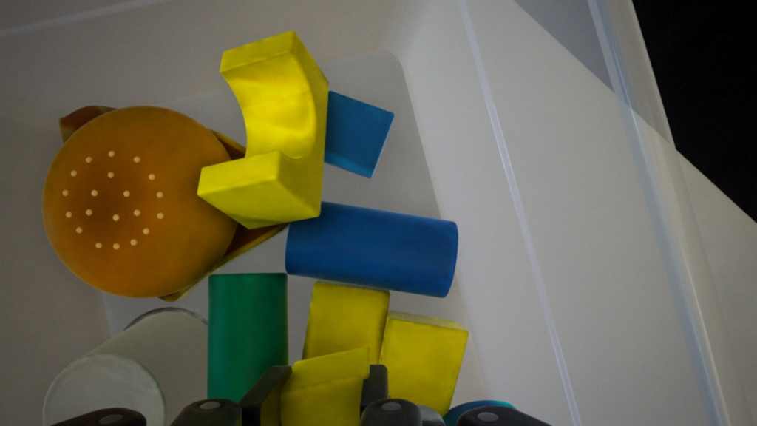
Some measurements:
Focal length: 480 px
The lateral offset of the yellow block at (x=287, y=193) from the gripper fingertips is 0.5 in to the left.
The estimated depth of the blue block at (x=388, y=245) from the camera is 6.7 in.
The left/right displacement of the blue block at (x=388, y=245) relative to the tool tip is 0.7 in to the right.
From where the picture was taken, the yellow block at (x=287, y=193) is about 5.9 in away.
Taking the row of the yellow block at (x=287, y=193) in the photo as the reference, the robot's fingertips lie below it.
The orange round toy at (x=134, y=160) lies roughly 4.1 in from the fingertips.
